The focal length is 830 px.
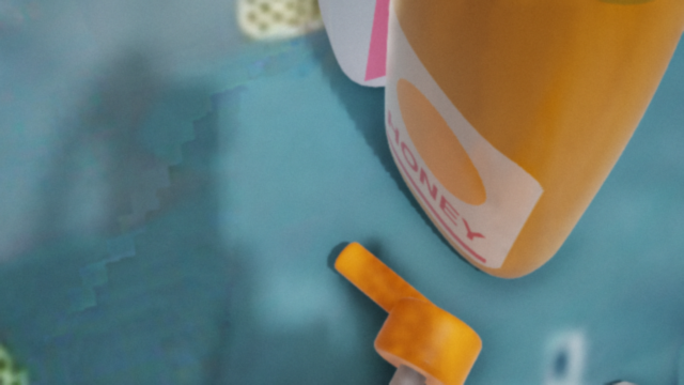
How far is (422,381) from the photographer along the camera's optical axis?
0.267m

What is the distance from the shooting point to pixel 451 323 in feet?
0.853

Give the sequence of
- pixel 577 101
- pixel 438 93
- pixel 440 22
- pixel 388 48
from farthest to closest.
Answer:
pixel 388 48 > pixel 438 93 > pixel 440 22 > pixel 577 101

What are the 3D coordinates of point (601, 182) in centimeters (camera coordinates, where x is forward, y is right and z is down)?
(21.8, 6.9, -0.3)

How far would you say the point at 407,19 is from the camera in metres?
0.210

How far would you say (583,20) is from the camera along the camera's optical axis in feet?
0.487

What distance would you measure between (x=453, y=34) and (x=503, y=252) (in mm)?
96

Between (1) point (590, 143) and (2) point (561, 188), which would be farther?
(2) point (561, 188)

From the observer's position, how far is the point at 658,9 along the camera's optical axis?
145 millimetres

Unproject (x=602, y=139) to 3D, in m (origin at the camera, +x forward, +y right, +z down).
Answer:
(0.184, 0.058, -0.012)

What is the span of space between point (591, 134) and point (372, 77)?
138 millimetres

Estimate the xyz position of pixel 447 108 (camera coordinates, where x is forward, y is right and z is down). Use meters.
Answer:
(0.216, 0.027, -0.022)

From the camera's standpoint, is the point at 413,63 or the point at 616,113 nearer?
the point at 616,113

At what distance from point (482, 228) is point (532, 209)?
0.109 feet

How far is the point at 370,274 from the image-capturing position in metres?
0.277

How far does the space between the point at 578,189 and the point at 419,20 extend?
0.194 ft

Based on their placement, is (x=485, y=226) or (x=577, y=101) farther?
(x=485, y=226)

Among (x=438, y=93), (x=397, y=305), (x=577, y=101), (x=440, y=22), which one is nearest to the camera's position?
(x=577, y=101)

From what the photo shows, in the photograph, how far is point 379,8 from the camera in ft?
0.870

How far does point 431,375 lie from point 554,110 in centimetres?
11.4

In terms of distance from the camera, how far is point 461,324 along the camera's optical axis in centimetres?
26.1

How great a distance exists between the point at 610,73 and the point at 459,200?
0.321 ft

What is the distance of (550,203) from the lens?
217 millimetres
